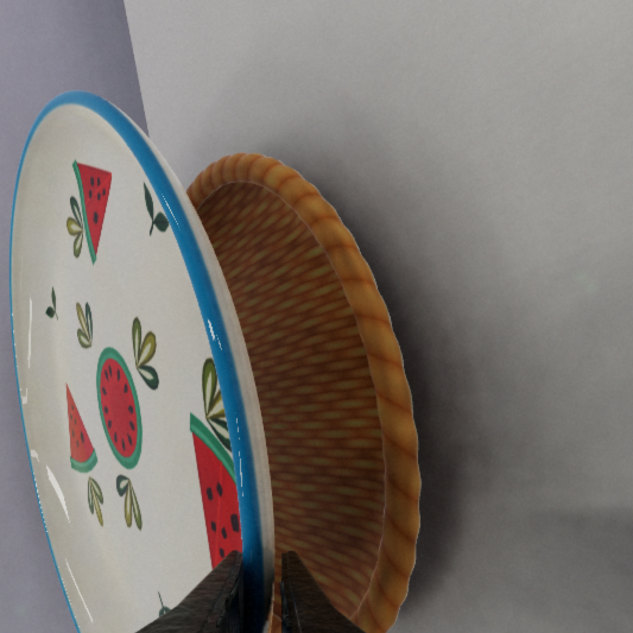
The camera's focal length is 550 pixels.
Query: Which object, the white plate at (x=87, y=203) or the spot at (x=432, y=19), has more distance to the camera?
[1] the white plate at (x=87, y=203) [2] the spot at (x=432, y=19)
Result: [1] the white plate at (x=87, y=203)
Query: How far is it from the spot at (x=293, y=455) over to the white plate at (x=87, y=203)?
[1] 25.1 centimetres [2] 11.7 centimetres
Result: [2] 11.7 centimetres
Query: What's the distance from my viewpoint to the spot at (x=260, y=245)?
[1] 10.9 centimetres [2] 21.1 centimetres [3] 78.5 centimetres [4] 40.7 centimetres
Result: [2] 21.1 centimetres
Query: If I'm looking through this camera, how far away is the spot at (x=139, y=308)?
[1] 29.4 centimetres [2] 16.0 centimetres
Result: [2] 16.0 centimetres
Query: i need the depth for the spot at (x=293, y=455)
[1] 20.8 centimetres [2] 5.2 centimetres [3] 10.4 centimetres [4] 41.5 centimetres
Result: [1] 20.8 centimetres
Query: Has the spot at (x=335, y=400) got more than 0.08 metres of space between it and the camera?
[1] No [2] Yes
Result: [2] Yes
